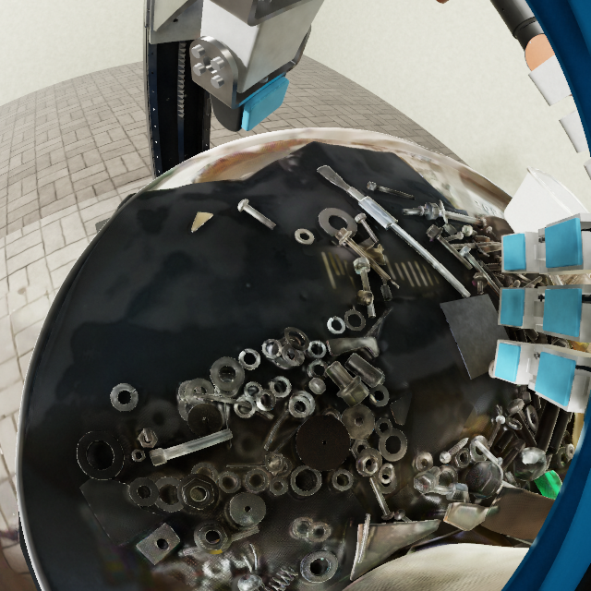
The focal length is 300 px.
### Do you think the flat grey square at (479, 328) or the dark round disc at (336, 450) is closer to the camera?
The dark round disc.

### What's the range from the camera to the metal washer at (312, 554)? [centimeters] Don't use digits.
Ten centimetres.

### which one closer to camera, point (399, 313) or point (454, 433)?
Point (454, 433).

